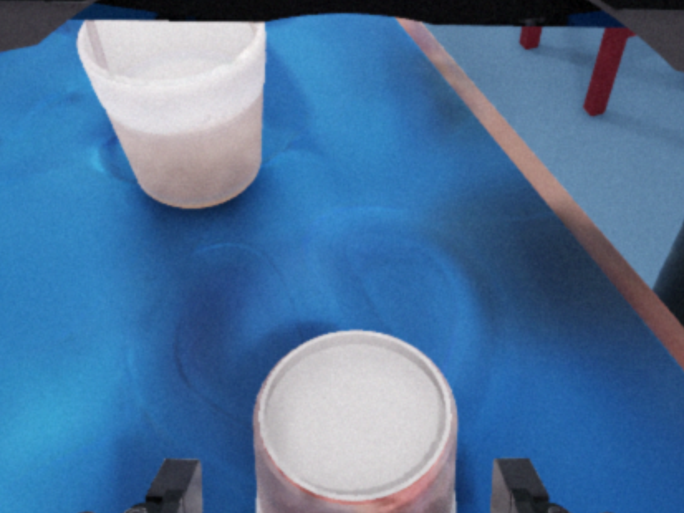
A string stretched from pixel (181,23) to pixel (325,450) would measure 0.22 metres.
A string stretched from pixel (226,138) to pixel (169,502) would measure 0.17 metres.
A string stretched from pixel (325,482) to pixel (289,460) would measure 0.01 metres.
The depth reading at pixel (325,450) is 0.19 metres.
